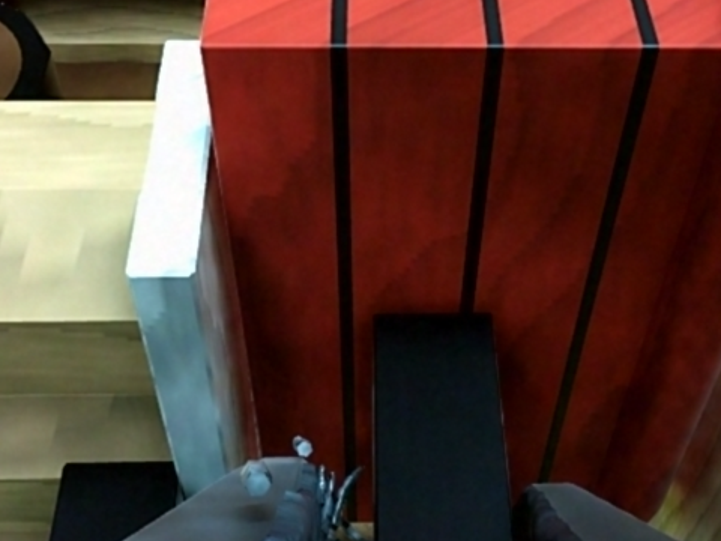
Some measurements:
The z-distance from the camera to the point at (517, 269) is 0.08 meters.
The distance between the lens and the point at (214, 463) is 0.08 meters.
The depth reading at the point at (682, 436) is 0.09 meters.
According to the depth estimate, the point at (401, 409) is 0.07 meters from the camera.
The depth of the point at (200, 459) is 0.08 meters.
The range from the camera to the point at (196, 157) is 0.07 meters.
